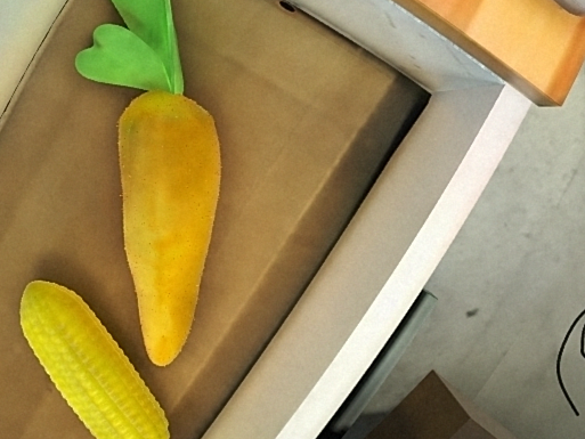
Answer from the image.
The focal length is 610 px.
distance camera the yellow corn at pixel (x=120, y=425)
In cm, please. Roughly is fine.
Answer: 23 centimeters
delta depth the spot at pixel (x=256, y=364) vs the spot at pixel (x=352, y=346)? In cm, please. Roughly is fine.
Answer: 7 centimeters
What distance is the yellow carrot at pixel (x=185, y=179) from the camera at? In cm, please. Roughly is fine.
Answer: 21 centimeters
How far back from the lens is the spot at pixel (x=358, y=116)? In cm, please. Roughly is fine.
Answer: 24 centimeters
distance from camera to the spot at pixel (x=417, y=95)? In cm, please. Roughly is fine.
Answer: 24 centimeters
